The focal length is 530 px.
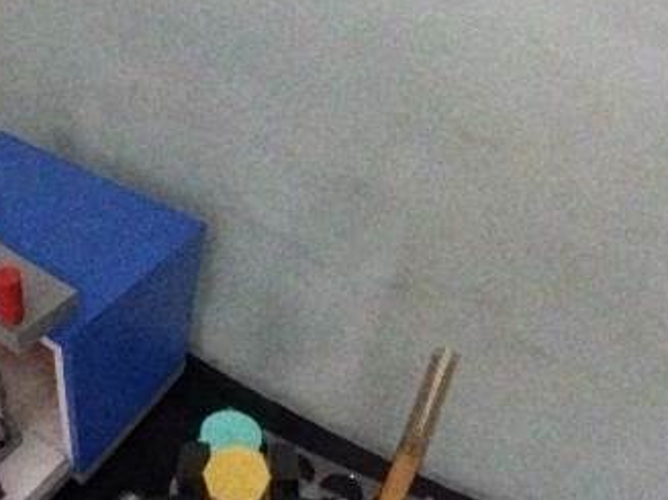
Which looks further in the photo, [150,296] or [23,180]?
[23,180]

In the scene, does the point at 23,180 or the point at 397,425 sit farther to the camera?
the point at 397,425

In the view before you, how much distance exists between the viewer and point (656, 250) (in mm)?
300

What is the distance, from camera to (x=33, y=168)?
375mm

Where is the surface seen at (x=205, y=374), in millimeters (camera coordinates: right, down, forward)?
(-116, 117, 475)

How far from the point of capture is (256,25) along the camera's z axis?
0.335 m

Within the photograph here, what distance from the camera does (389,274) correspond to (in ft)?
1.256

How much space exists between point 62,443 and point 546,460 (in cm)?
37.6

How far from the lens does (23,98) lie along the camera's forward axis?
0.459 meters

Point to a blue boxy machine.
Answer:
(11,282)

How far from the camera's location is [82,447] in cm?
32.0

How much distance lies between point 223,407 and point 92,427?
0.143m

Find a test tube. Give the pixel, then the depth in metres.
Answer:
(427, 415), 0.299 metres

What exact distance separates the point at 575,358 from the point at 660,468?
0.145 m

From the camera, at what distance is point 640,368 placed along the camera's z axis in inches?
13.27

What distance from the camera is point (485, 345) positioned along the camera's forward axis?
37.8 cm

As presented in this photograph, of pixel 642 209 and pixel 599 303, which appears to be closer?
pixel 642 209

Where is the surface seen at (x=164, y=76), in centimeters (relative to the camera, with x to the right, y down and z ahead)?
(-13.0, -13.3, 38.2)

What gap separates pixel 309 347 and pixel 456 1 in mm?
293
